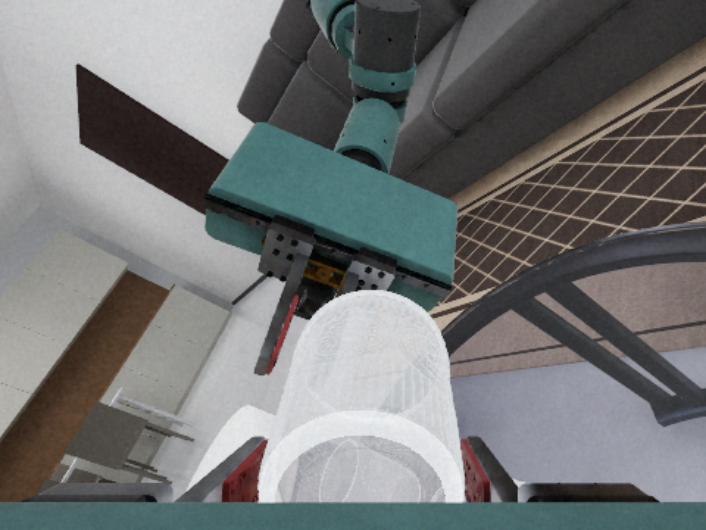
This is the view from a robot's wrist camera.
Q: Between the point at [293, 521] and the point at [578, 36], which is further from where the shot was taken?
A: The point at [578, 36] is the more distant one.
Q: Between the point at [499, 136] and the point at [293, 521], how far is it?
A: 155.5 cm
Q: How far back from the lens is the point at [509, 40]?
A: It's 115.2 cm away.
